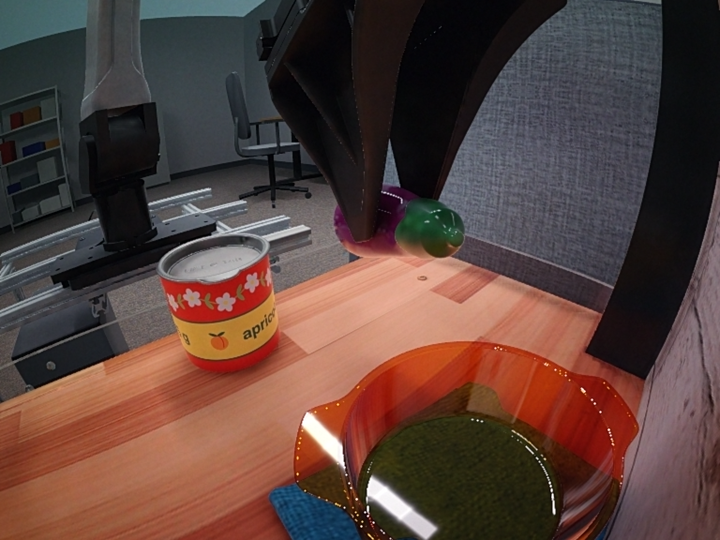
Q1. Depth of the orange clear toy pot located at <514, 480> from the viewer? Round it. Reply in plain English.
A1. The range from the camera to the orange clear toy pot located at <514, 480> is 4 inches.

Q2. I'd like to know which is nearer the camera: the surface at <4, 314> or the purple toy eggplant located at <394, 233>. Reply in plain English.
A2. Measured from the camera, the closer of the surface at <4, 314> and the purple toy eggplant located at <394, 233> is the purple toy eggplant located at <394, 233>.

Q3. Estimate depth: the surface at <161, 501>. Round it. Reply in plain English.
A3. Along the camera's viewing axis, the surface at <161, 501> is 4 inches out.

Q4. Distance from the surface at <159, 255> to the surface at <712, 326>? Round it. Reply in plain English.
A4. The Euclidean distance from the surface at <712, 326> to the surface at <159, 255> measures 16 inches.

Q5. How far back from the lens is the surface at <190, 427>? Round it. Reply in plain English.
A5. The surface at <190, 427> has a depth from the camera of 5 inches.

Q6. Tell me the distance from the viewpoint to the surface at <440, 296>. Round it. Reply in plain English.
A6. The range from the camera to the surface at <440, 296> is 9 inches.

